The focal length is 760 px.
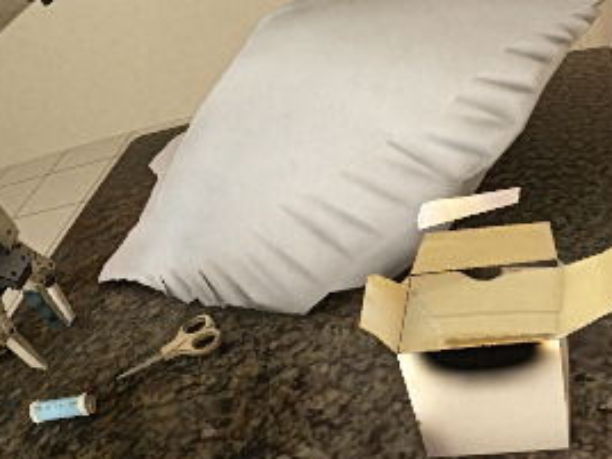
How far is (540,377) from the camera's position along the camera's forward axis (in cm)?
44.0

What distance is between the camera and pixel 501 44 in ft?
2.02

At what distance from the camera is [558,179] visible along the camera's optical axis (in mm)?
746

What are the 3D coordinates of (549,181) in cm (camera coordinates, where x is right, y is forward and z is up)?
(24.6, 74.7, 5.2)

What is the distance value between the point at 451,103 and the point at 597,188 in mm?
209

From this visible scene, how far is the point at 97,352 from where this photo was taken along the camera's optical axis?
72.8 centimetres

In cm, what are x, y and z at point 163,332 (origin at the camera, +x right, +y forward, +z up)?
(-13.9, 72.3, -9.8)

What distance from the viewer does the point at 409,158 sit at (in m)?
0.62

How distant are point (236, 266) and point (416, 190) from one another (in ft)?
0.60

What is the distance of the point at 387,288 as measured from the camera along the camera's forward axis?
1.594 ft

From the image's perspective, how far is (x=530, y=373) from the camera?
439 mm

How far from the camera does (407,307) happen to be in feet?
1.59
